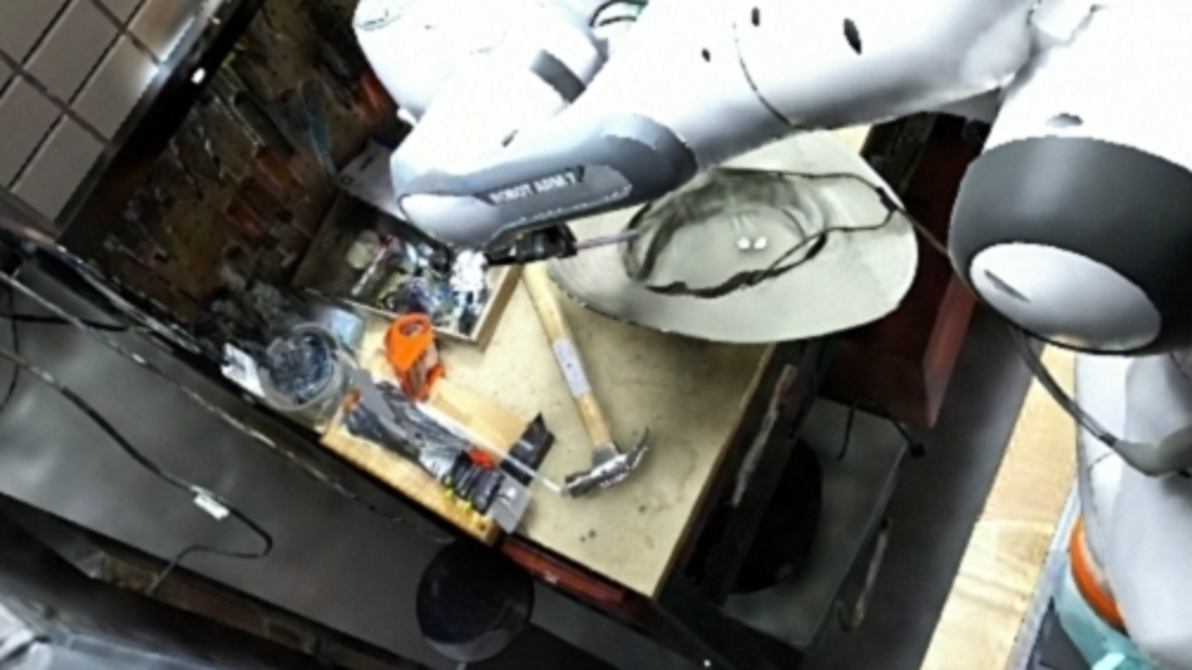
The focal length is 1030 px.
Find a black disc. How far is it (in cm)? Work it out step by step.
Pixel: (469, 619)
Endpoints: (435, 556), (513, 647)
Apparent size = sqrt((513 - 435)^2 + (647 - 556)^2) = 120 px
Real size: about 15.4 cm
Depth = focal length * real size / apparent size = 1030 * 15.4 / 120 = 132.2 cm
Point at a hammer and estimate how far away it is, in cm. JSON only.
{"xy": [613, 474], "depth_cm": 106.9}
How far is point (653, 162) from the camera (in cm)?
53.3
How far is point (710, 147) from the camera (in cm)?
53.1
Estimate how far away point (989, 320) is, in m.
1.915
